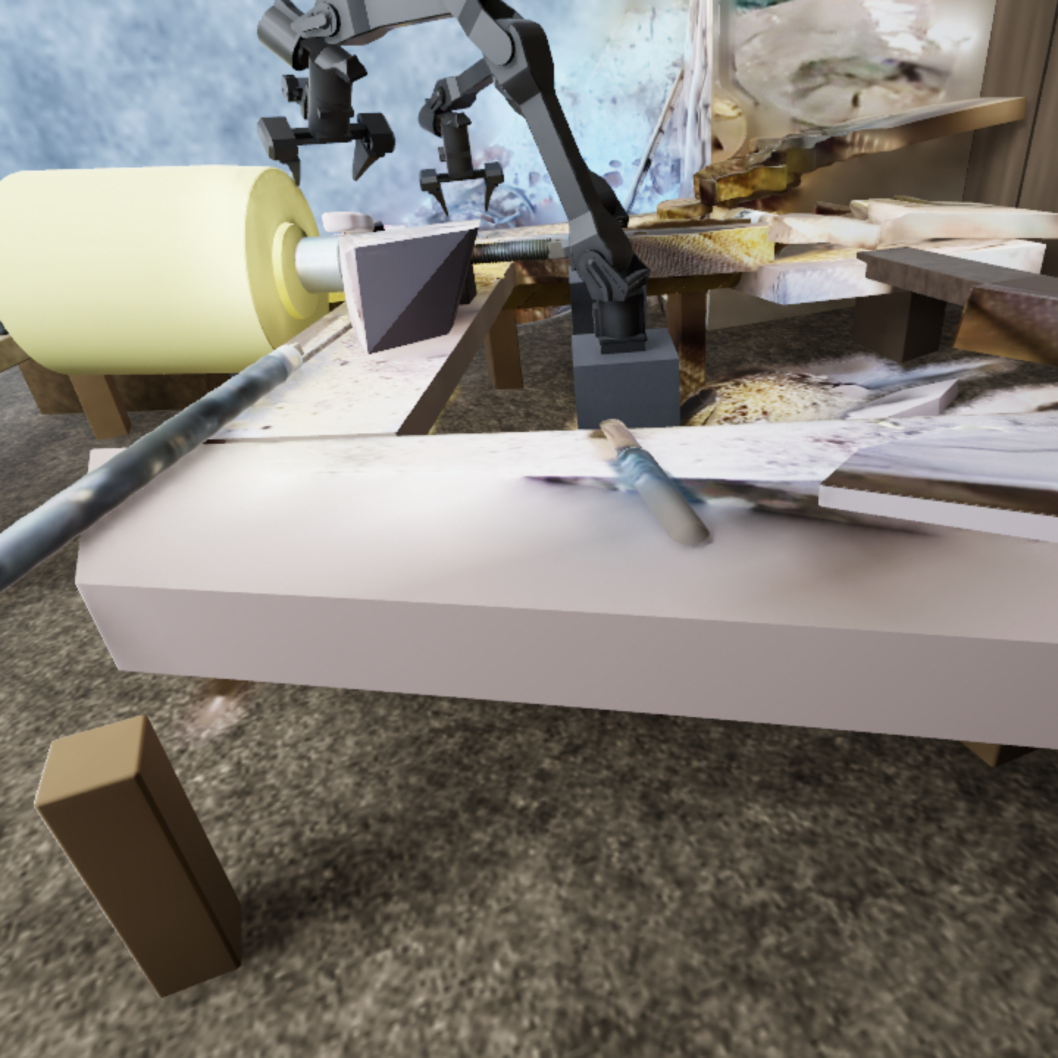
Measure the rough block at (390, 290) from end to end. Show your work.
Physical size ≈ 17.5 cm
Edge pixels: (345, 296), (464, 281)
Apparent size = √((464 - 345)² + (296 - 281)²) = 120 px
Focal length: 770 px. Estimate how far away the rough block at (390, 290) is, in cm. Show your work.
Depth = focal length × physical size / apparent size = 770 × 17.5 / 120 = 112.3 cm
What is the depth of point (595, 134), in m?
2.820
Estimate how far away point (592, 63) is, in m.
2.696
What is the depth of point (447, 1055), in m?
0.622
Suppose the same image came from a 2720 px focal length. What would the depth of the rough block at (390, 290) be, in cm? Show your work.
Depth = focal length × physical size / apparent size = 2720 × 17.5 / 120 = 396.7 cm
